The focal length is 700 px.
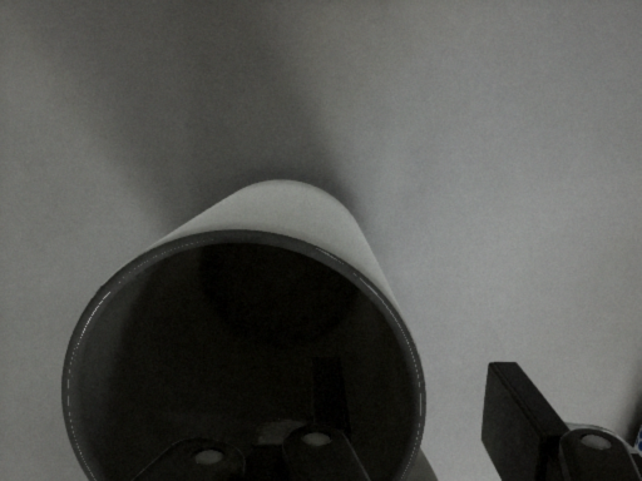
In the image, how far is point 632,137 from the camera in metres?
0.270

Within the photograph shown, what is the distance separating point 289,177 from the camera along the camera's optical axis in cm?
27.7

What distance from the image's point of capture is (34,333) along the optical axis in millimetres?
294

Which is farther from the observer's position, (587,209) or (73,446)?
(587,209)

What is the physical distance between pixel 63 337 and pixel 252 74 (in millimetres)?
136

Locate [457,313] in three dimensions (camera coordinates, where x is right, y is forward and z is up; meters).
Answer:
(0.056, 0.288, -0.030)

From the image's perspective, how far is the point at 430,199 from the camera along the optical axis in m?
0.277

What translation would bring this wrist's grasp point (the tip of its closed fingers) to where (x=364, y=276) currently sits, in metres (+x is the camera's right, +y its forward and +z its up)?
(-0.013, -0.019, 0.030)

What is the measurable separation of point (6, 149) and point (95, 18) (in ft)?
0.208

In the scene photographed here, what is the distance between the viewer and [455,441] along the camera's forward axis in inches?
11.85

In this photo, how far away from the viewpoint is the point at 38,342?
295mm

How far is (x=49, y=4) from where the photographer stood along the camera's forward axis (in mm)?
264

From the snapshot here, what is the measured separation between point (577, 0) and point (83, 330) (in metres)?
0.211

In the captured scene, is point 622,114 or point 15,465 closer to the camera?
point 622,114

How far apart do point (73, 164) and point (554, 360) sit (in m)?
0.212

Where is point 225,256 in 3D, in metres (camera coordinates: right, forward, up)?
(-0.038, 0.277, -0.006)

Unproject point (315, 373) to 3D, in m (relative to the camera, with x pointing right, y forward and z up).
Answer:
(-0.001, 0.156, -0.030)

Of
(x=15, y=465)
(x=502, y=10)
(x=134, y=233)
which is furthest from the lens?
(x=15, y=465)

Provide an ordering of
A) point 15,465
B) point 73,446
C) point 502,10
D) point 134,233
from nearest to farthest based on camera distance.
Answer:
point 73,446 → point 502,10 → point 134,233 → point 15,465

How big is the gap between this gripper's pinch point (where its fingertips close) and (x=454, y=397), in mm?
133

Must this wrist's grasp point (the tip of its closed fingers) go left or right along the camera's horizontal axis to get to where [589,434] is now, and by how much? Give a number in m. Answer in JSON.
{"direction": "right", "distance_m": 0.027}

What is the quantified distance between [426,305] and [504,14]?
11.7 cm

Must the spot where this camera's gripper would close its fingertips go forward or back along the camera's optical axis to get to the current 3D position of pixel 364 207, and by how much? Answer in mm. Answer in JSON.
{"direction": "forward", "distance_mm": 107}

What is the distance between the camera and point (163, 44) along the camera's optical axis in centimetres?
26.6

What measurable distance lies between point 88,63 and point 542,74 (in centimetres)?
17.4

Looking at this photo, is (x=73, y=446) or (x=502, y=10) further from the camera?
(x=502, y=10)

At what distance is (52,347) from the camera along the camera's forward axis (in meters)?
0.295
